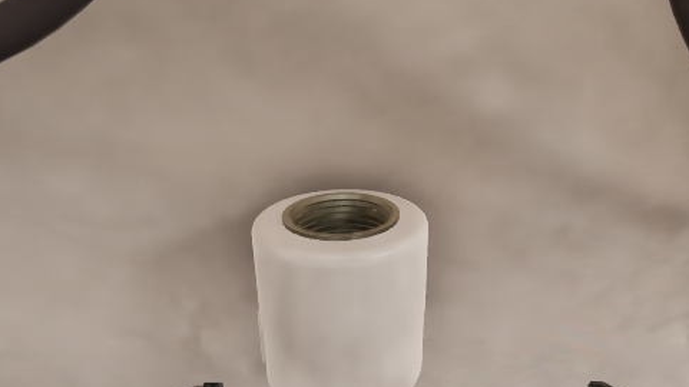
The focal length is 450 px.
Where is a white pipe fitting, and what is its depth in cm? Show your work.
Location: (365, 331)
Endpoints: (259, 305), (425, 305)
Size in the image = 425 − 259 = 166 px
Real size ≈ 3.8 cm
Distance = focal length × real size ÷ size in the image = 450 × 3.8 ÷ 166 = 10.3 cm
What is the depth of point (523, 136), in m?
0.126
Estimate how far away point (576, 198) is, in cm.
13.3
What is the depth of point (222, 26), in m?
0.114
